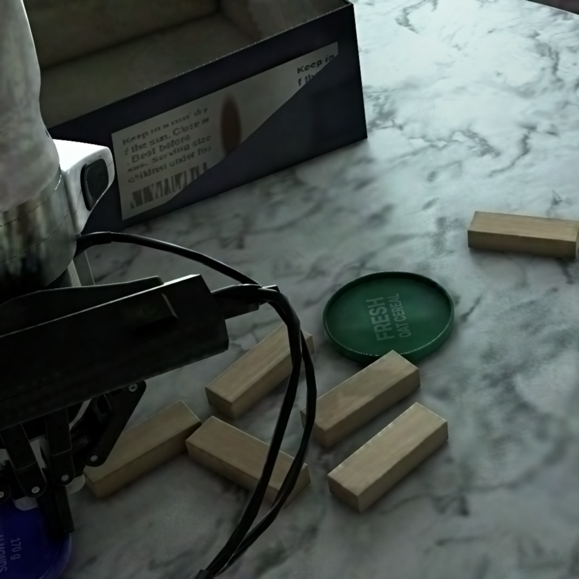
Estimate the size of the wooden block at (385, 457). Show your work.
Physical size ≈ 7.8 cm
Edge pixels: (338, 498), (436, 414)
Apparent size = √((436 − 338)² + (498 − 414)²) = 129 px
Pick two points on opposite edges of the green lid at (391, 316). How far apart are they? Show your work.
Physical size ≈ 8.8 cm
Edge pixels: (322, 321), (454, 313)
Apparent size = √((454 − 322)² + (321 − 313)²) = 132 px
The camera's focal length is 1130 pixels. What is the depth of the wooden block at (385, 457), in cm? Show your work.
Distance from the camera = focal length × physical size / apparent size = 1130 × 7.8 / 129 = 68.3 cm
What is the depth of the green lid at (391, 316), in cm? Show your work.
Distance from the camera = focal length × physical size / apparent size = 1130 × 8.8 / 132 = 75.3 cm
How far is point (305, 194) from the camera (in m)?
0.888
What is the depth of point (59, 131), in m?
0.812
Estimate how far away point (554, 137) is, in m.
0.901
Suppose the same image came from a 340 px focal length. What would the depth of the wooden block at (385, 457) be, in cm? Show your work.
Distance from the camera = focal length × physical size / apparent size = 340 × 7.8 / 129 = 20.6 cm
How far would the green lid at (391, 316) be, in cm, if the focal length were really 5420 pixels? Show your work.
Distance from the camera = focal length × physical size / apparent size = 5420 × 8.8 / 132 = 361.3 cm
